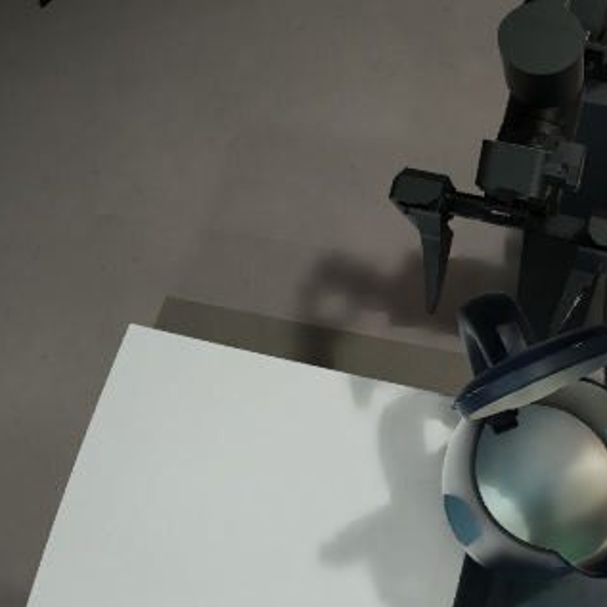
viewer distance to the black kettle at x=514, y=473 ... 56 cm
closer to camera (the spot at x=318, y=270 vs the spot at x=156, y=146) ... the spot at x=318, y=270
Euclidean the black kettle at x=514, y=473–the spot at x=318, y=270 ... 109 cm
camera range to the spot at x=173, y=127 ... 194 cm
